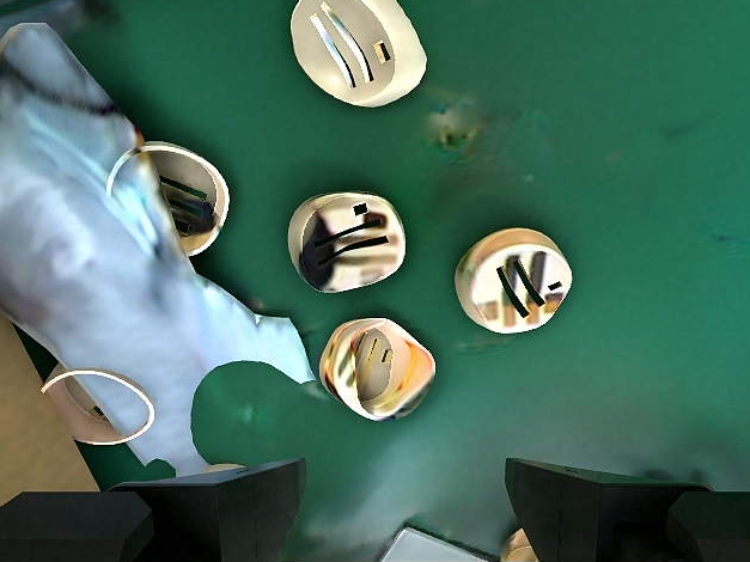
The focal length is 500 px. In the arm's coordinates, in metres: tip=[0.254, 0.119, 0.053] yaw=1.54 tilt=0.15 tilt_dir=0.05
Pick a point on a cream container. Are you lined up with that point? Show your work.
Cream container: pixel (486, 285)
Going straight down, the gripper lands at: (401, 360)
Gap right in the picture: about 0.044 m
Gap up in the picture: about 0.048 m
Picture right, in the arm's axes = (cos(yaw), sin(yaw)) = (cos(1.54), sin(1.54)) = (0.031, 1.000)
Picture up, in the arm's axes = (-sin(yaw), cos(yaw)) = (-1.000, 0.031)
Move = gap right * picture right + gap up * picture up = 0.044 * (0.031, 1.000) + 0.048 * (-1.000, 0.031) = (-0.047, 0.045) m
New position = tip + move = (0.254, 0.119) + (-0.047, 0.045) = (0.207, 0.164) m
Length of the move = sqrt((-0.047)^2 + 0.045^2) = 0.065 m
Lined up (within 0.02 m)? 0.065 >= 0.02, so no
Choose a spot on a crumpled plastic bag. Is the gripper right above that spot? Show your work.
Crumpled plastic bag: pixel (67, 230)
Going straight down, the gripper lands at: (401, 360)
Gap right in the picture: about -0.153 m
Gap up in the picture: about 0.080 m
Picture right, in the arm's axes = (cos(yaw), sin(yaw)) = (cos(1.54), sin(1.54)) = (0.031, 1.000)
Picture up, in the arm's axes = (-sin(yaw), cos(yaw)) = (-1.000, 0.031)
Move = gap right * picture right + gap up * picture up = -0.153 * (0.031, 1.000) + 0.080 * (-1.000, 0.031) = (-0.085, -0.151) m
New position = tip + move = (0.254, 0.119) + (-0.085, -0.151) = (0.169, -0.032) m
Length of the move = sqrt((-0.085)^2 + (-0.151)^2) = 0.173 m
Lined up (within 0.02 m)? 0.173 >= 0.02, so no
